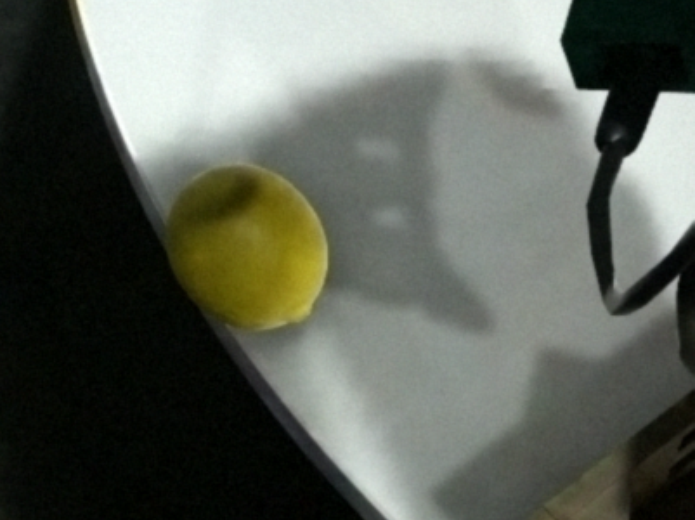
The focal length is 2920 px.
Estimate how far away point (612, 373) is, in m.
1.046
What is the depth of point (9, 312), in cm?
190.7
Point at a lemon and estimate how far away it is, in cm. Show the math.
Location: (236, 260)
Edge pixels: (246, 164), (246, 329)
Size in pixels = 329 - 164 = 165 px
True size ~ 5.8 cm
Depth = focal length * true size / size in pixels = 2920 * 5.8 / 165 = 102.6 cm
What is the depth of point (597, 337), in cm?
105.4
